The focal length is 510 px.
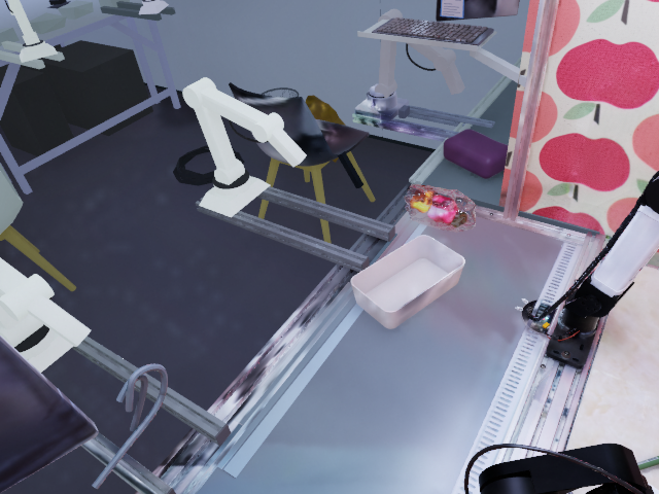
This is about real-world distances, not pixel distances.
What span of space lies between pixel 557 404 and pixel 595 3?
2.436 ft

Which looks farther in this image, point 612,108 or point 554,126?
point 554,126

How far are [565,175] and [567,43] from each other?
0.30 m

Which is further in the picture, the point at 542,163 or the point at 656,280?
the point at 542,163

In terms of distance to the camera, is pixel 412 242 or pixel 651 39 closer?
pixel 651 39

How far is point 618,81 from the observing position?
1.01 metres

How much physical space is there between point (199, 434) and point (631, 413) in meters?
0.75

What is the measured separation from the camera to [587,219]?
1.23 metres

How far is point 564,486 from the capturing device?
0.38 metres

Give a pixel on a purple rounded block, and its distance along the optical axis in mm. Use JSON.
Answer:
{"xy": [486, 161], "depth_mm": 1390}

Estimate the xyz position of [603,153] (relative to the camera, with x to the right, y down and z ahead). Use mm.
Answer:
(596, -202, 1105)

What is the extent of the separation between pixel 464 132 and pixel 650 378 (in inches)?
32.96

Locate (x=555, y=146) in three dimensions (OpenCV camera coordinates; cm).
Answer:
(51.4, -22.8, 115.8)

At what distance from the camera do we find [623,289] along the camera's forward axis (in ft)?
2.84

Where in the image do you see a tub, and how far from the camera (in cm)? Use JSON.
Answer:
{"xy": [430, 267], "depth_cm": 118.0}

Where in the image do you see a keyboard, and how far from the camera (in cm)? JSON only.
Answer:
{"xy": [442, 29], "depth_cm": 132.2}

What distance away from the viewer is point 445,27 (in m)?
1.33

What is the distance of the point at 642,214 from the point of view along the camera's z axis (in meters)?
0.77

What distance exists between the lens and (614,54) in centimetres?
98.2

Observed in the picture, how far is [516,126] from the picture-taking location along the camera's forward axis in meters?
1.18
